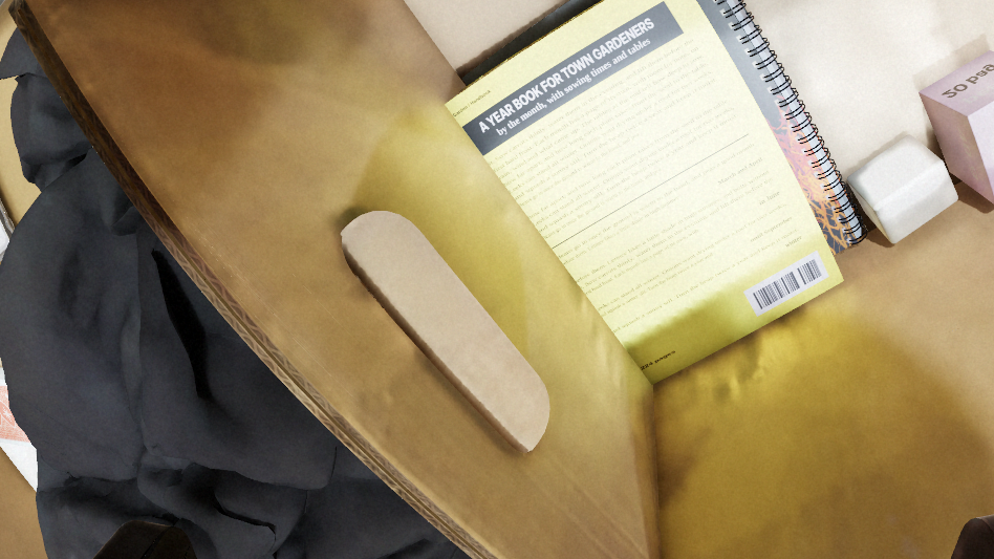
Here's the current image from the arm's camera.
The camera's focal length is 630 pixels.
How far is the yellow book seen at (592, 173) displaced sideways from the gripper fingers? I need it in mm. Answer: 19 millimetres right
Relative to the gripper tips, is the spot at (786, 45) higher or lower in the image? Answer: higher
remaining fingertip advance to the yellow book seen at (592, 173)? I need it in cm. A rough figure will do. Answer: roughly 27 centimetres
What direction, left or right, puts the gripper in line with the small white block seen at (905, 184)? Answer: right
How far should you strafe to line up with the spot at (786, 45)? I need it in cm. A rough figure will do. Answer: 13 centimetres right
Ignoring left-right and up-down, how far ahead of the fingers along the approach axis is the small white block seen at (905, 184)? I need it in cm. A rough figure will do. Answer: roughly 26 centimetres
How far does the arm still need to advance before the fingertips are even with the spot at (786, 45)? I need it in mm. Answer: roughly 289 millimetres
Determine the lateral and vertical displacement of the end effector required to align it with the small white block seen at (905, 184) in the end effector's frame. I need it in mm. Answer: 198 millimetres right / 22 millimetres up
